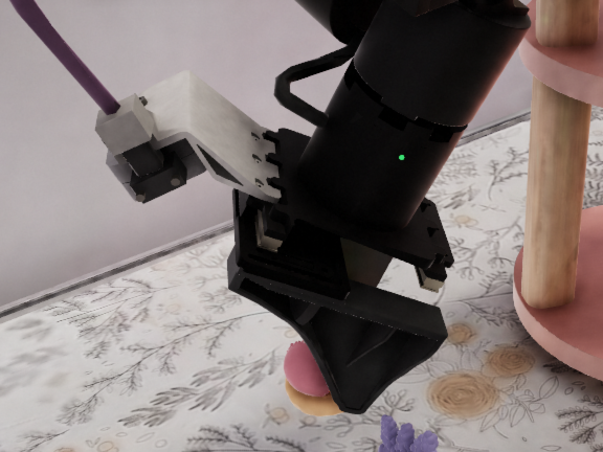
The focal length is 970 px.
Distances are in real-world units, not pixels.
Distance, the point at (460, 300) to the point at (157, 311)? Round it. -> 20 cm
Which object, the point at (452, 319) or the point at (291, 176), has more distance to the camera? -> The point at (452, 319)
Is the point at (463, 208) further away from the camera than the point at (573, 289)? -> Yes
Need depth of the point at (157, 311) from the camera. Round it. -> 66 cm
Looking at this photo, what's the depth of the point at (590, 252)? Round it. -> 62 cm
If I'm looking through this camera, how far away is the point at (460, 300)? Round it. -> 64 cm
